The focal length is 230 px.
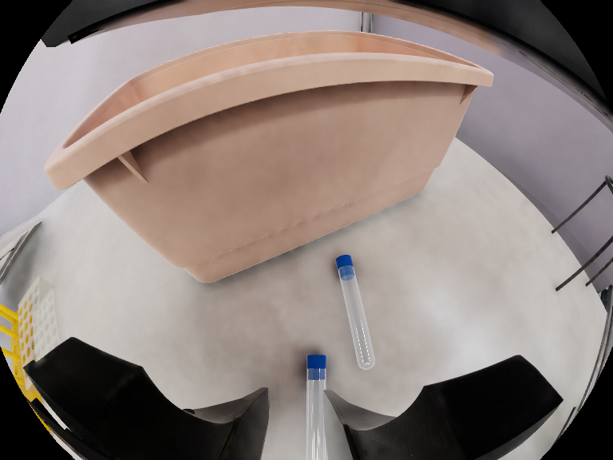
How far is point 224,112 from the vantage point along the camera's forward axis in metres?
0.071

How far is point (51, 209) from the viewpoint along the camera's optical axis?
26.6cm

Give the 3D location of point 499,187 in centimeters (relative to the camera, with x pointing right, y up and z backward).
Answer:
(27.0, 6.0, -23.2)

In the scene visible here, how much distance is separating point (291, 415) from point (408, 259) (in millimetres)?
151

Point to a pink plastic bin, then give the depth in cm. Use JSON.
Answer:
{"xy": [371, 107], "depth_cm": 9.8}

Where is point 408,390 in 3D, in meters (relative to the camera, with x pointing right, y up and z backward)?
(0.069, -0.109, -0.115)

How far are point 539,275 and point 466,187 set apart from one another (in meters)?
0.143

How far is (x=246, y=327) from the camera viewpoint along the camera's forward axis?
15.0 cm

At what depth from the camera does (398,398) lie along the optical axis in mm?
113

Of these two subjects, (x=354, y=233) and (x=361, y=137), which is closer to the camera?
(x=361, y=137)

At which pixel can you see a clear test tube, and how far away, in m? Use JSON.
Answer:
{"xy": [361, 325], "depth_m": 0.136}

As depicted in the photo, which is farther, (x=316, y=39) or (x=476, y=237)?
(x=316, y=39)

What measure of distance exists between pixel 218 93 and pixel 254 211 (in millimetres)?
71

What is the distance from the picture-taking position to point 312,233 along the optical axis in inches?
6.90

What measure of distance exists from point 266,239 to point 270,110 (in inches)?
3.59

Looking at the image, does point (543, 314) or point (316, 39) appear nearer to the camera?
point (543, 314)

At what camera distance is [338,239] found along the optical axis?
19.3 centimetres

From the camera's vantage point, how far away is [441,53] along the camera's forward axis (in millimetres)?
134

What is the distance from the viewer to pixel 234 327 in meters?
0.150
